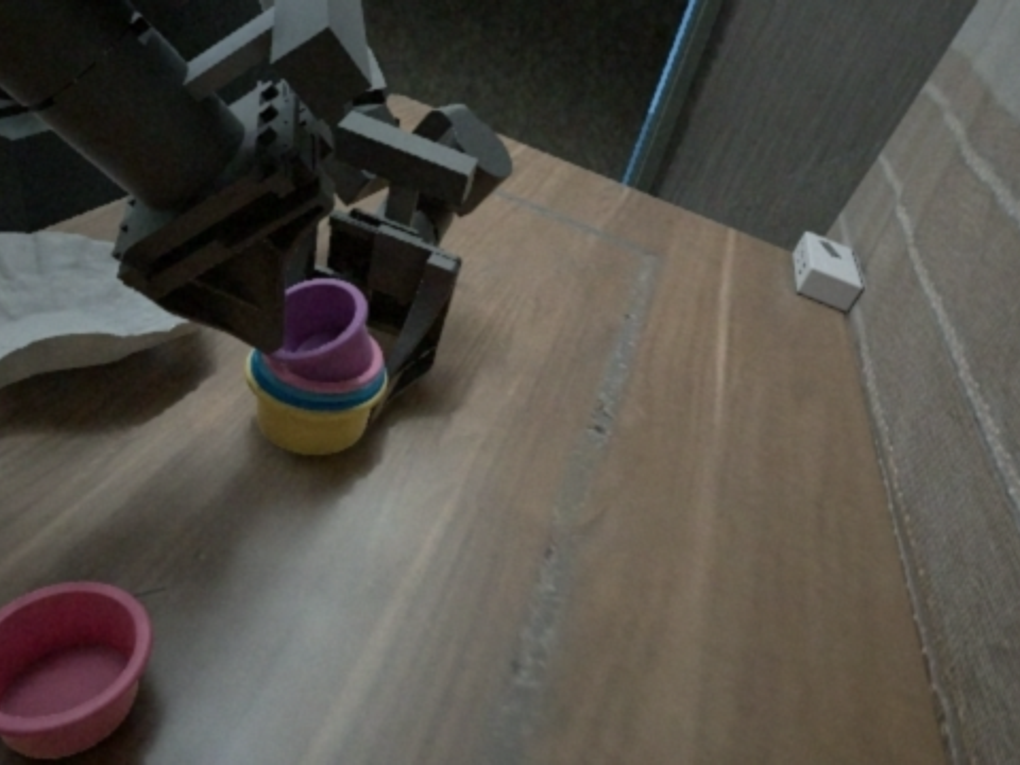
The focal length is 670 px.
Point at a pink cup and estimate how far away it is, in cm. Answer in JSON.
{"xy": [15, 676], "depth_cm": 28.6}
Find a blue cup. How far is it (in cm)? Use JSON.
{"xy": [343, 404], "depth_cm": 40.8}
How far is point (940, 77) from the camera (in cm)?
93.6
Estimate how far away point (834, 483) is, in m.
0.584
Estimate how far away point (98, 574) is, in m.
0.336
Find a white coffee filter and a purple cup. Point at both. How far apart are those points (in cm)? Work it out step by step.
White coffee filter: at (43, 304), depth ≈ 46.1 cm
Purple cup: at (338, 330), depth ≈ 44.7 cm
Offset across the image ≈ 20.7 cm
Depth offset = 46.1 - 44.7 = 1.4 cm
Straight-line distance = √(offset across the image² + depth offset²) = √(20.7² + 1.4²) = 20.7 cm
